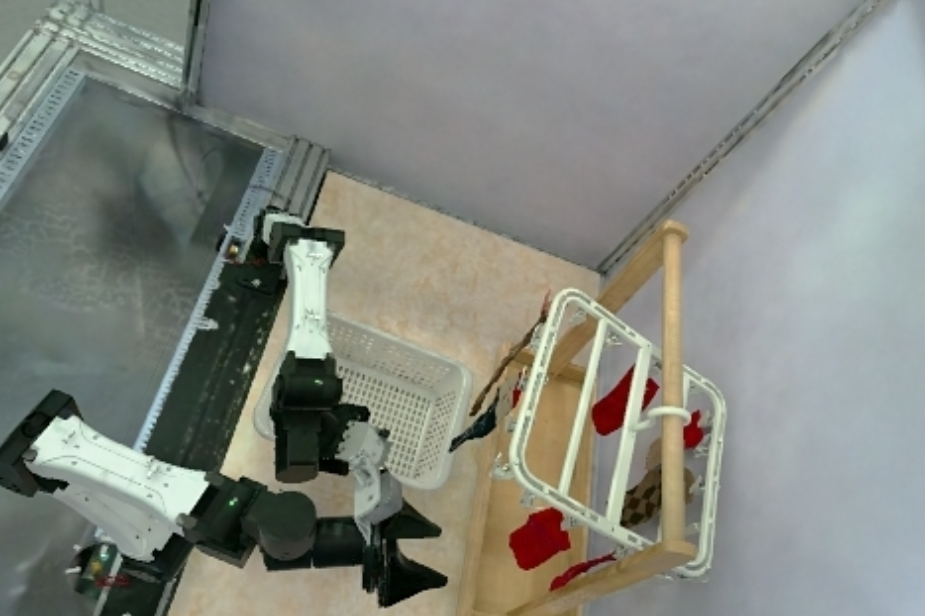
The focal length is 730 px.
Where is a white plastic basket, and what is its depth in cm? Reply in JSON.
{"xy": [430, 480], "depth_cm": 129.7}
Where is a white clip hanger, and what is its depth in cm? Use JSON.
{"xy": [696, 575], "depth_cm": 105.8}
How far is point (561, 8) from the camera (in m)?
1.322
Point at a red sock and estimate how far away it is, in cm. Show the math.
Position in the image: (527, 539)
Opposite edges: (528, 514), (548, 558)
Size in the image = sqrt((548 - 528)^2 + (558 - 514)^2) = 48 px
True size ≈ 7.6 cm
Distance = focal length * true size / size in the image = 730 * 7.6 / 48 = 115.6 cm
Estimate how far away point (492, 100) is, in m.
1.507
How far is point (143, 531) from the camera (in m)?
0.971
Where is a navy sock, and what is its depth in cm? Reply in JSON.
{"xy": [502, 403], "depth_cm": 108.0}
